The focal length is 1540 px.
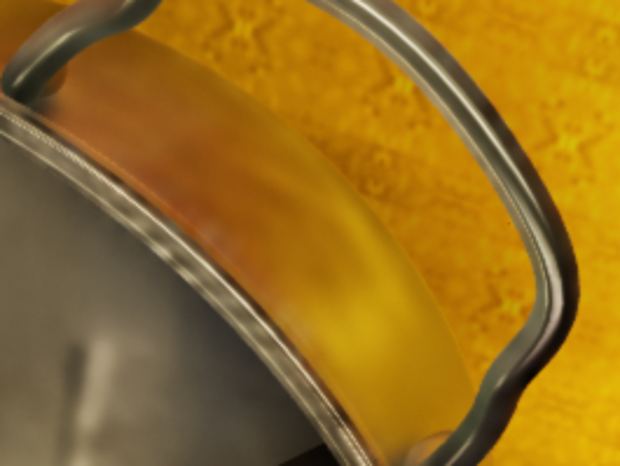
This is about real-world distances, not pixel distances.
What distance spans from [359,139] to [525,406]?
3.0cm

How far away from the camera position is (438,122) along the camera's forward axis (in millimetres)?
133

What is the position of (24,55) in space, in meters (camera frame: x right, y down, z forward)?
(-0.017, -0.011, 0.096)

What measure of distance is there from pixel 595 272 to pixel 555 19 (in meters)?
0.023

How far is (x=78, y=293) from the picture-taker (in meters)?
0.136

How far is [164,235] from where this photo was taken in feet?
0.294

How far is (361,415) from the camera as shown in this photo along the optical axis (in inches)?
3.92

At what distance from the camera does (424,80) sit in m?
0.084

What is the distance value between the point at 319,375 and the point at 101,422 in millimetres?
55

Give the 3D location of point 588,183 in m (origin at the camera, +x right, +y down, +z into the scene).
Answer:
(0.024, -0.004, 0.130)

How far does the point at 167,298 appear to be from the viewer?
0.434 ft

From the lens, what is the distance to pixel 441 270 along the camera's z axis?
0.458 feet

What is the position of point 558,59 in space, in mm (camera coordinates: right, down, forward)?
(20, -14, 126)

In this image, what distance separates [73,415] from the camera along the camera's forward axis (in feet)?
0.465

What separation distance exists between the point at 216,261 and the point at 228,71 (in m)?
0.051

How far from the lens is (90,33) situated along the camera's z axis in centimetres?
9.3
